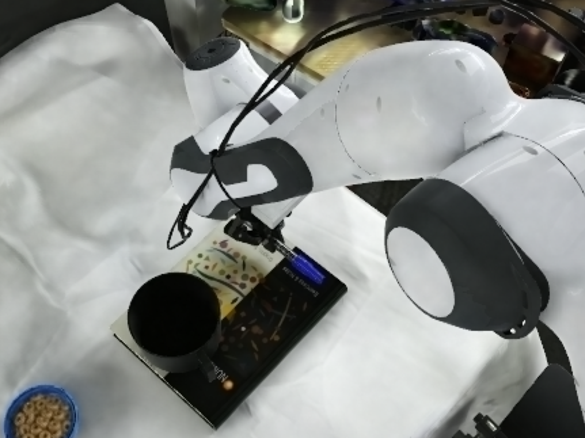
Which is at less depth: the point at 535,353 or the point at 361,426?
point at 361,426

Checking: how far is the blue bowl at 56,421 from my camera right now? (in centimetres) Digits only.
102.8

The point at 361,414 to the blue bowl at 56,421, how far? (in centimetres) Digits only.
41.9

